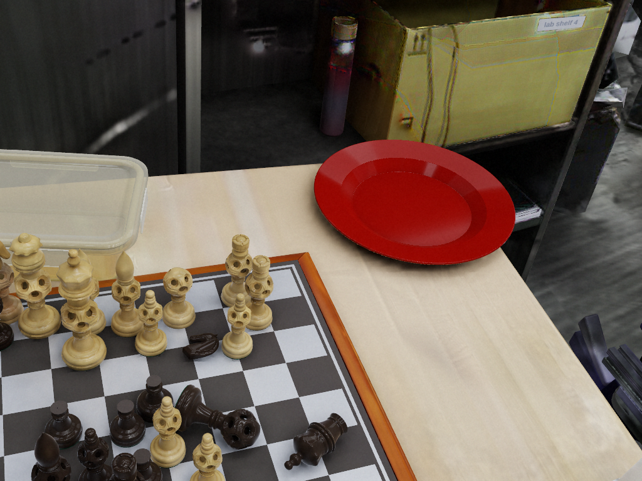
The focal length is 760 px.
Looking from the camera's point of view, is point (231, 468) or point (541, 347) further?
point (541, 347)

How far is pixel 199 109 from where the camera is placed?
47.34 inches

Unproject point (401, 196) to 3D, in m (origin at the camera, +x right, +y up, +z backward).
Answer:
(0.098, 0.053, -0.927)

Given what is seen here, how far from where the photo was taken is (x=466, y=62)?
4.660ft

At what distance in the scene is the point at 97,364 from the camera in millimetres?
657

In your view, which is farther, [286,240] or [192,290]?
[286,240]

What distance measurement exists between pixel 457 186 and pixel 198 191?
0.32 m

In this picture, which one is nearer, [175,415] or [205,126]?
[175,415]

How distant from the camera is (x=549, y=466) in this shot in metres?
0.66

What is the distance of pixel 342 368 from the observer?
27.11 inches

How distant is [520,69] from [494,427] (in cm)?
98.8

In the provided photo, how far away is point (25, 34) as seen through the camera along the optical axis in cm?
100.5

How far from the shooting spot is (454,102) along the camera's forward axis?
147.1cm

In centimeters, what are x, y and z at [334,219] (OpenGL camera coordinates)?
(1.5, 2.3, -85.3)

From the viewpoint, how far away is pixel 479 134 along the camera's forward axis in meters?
1.56

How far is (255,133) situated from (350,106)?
0.668ft

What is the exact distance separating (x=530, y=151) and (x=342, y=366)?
127.3 centimetres
